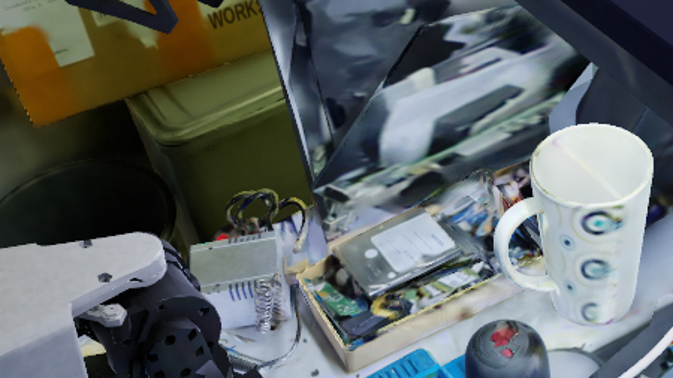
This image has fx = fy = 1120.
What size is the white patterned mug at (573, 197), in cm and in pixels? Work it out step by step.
True size ≈ 15.5 cm
Edge pixels: (557, 310), (585, 124)
Apparent size = √((585 − 557)² + (310 − 124)²) = 188 px
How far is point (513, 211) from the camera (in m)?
0.820
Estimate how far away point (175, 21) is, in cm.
82.5
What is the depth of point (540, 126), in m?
1.014
